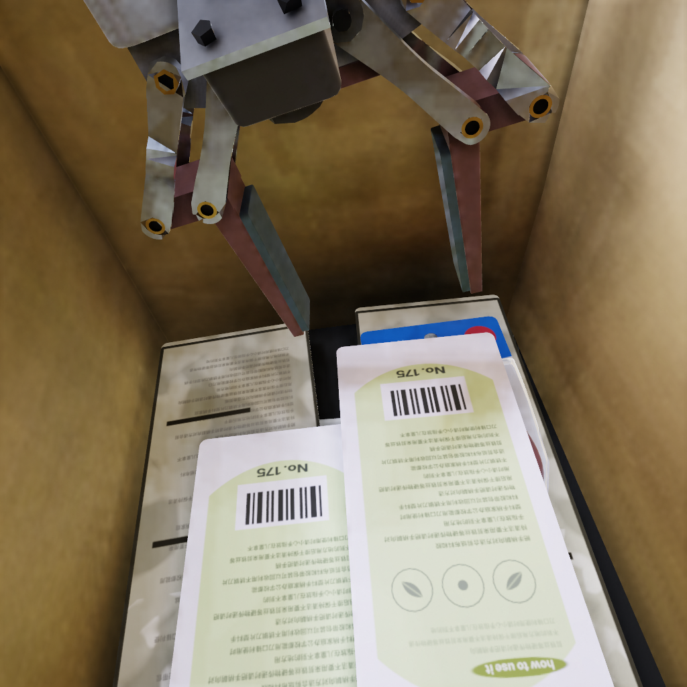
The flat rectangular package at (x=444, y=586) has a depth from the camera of 17.6 cm.
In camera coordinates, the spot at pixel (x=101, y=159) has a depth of 22.2 cm.
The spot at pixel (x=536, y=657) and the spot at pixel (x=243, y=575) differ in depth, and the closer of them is the spot at pixel (x=536, y=657).
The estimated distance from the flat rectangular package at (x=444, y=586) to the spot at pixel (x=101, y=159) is 23.6 cm.
